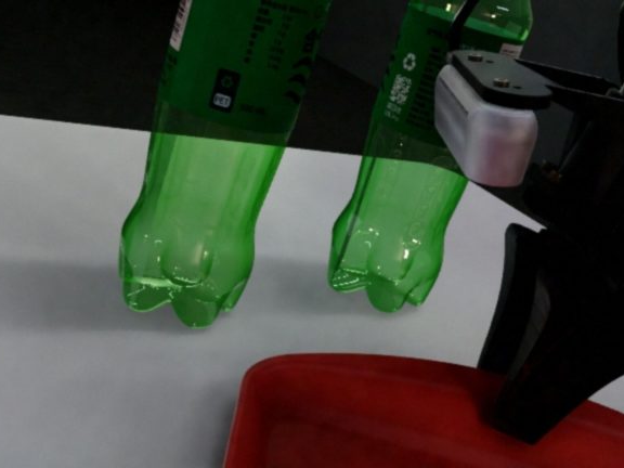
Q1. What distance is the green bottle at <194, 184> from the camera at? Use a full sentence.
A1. The camera is separated from the green bottle at <194, 184> by 41.6 cm.

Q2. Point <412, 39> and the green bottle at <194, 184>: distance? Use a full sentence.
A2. Measured point to point, point <412, 39> and the green bottle at <194, 184> are 14.5 cm apart.

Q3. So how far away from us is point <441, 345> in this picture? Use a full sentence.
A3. The camera is separated from point <441, 345> by 51.3 cm.

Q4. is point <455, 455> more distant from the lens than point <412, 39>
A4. Nope

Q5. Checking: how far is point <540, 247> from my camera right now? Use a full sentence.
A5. Point <540, 247> sits 41.4 cm from the camera.

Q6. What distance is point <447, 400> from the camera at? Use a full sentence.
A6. The photo places point <447, 400> at a depth of 41.0 cm.

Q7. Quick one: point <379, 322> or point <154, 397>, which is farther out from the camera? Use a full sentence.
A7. Of point <154, 397> and point <379, 322>, the camera is farther from point <379, 322>.

